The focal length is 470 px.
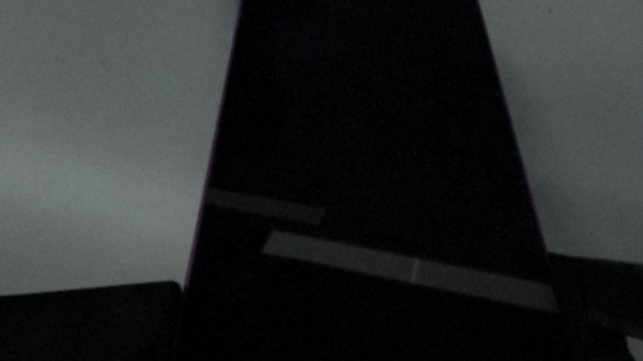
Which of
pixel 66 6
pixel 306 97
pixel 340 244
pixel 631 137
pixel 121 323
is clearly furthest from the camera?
pixel 66 6

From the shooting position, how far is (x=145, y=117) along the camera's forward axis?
195 millimetres

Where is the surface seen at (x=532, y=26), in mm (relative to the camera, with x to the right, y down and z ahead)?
(91, -67, 197)

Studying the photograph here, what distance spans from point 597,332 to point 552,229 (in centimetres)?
10.7

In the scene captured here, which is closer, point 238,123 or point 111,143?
point 238,123

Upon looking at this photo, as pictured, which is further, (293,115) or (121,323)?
(293,115)

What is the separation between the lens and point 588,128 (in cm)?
18.6

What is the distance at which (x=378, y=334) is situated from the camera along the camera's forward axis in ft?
0.275

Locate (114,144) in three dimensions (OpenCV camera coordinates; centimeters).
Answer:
(-8.3, -1.5, 19.3)

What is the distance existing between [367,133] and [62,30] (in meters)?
0.164

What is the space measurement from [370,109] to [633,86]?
0.142 meters

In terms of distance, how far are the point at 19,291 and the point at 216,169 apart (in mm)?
125

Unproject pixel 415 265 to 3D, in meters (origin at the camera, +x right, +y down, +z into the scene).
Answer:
(0.018, 0.017, 0.091)

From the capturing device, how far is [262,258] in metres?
0.093

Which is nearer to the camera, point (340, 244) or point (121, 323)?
point (121, 323)

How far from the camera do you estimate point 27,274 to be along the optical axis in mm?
183

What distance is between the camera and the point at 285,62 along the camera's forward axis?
123mm

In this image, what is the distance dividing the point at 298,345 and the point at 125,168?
0.441 feet

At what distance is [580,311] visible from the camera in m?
0.078

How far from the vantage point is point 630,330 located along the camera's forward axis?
6.3cm

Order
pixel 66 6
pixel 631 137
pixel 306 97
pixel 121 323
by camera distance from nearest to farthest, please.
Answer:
1. pixel 121 323
2. pixel 306 97
3. pixel 631 137
4. pixel 66 6

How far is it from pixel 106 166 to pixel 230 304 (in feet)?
0.417

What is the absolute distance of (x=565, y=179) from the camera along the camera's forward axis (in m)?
0.181
